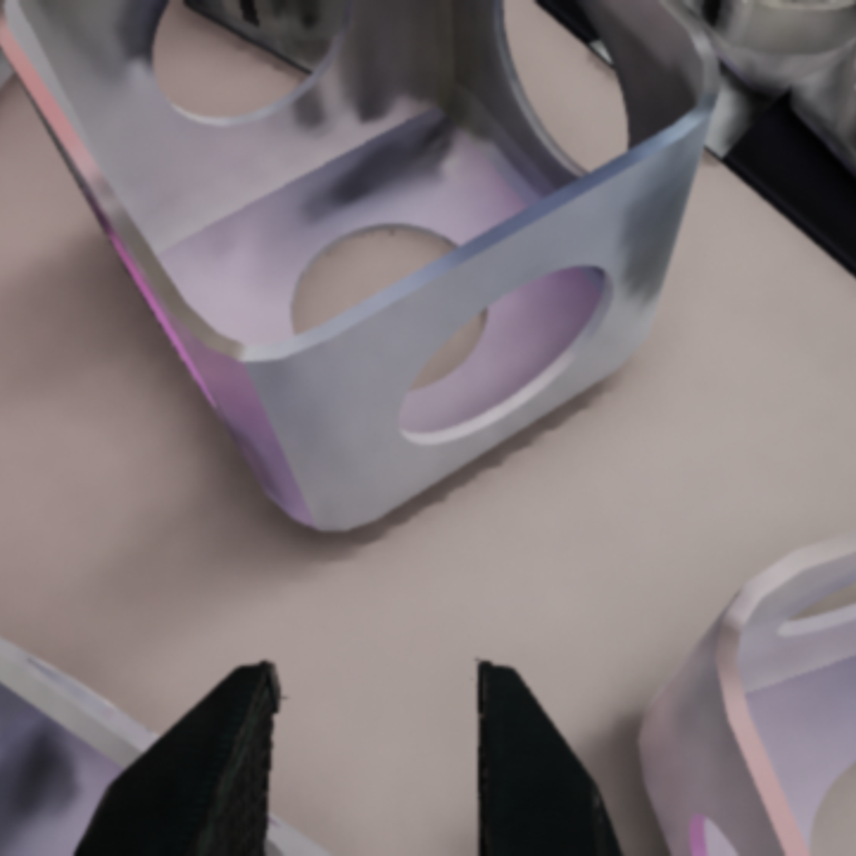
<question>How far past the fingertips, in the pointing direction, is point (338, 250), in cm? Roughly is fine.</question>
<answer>14 centimeters</answer>
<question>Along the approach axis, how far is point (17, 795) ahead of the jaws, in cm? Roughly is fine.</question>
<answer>4 centimeters</answer>
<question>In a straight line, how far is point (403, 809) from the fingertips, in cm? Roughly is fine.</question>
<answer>9 centimeters</answer>
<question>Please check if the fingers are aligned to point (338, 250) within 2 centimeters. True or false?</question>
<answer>false</answer>
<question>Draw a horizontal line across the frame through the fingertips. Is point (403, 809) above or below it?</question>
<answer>below</answer>
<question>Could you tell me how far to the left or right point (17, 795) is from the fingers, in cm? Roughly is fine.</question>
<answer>6 centimeters to the left</answer>
